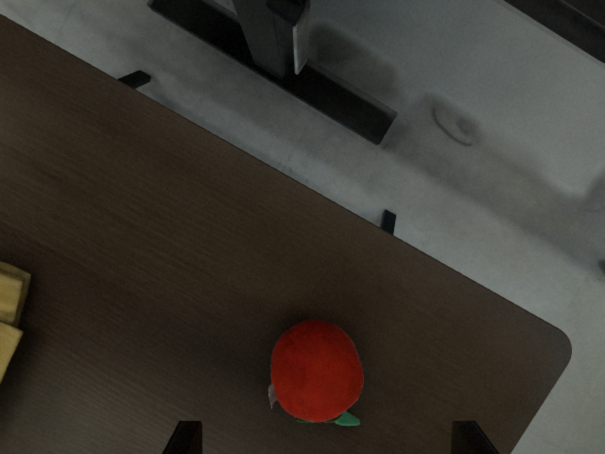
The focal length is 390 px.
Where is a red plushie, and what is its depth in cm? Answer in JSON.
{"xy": [315, 349], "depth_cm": 19.4}
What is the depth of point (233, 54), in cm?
82.9
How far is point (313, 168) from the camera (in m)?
0.925
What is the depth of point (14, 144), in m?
0.224
